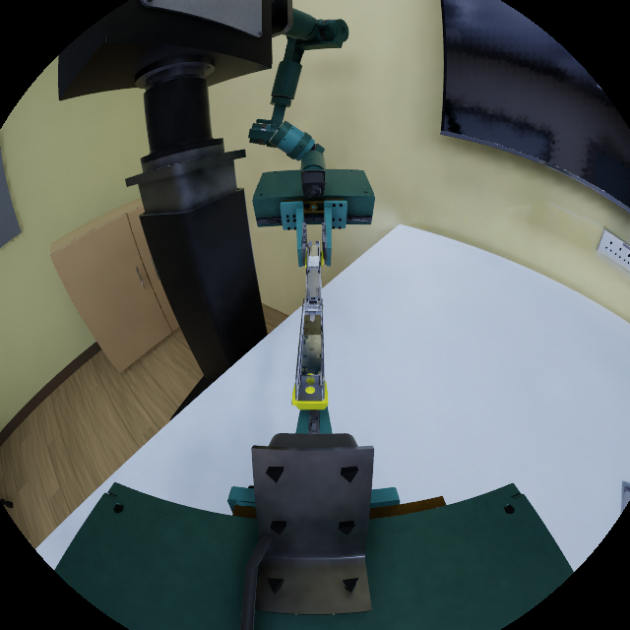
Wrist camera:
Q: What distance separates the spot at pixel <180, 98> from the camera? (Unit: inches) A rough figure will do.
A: 8 inches
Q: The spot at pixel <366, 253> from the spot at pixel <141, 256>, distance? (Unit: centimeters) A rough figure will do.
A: 116 centimeters
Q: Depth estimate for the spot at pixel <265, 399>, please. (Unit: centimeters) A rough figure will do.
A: 33 centimeters
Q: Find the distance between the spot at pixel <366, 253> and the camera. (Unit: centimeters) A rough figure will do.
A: 67 centimeters
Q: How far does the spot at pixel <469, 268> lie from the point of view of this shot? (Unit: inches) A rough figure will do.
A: 24 inches
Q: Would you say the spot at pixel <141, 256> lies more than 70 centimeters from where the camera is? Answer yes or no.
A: yes
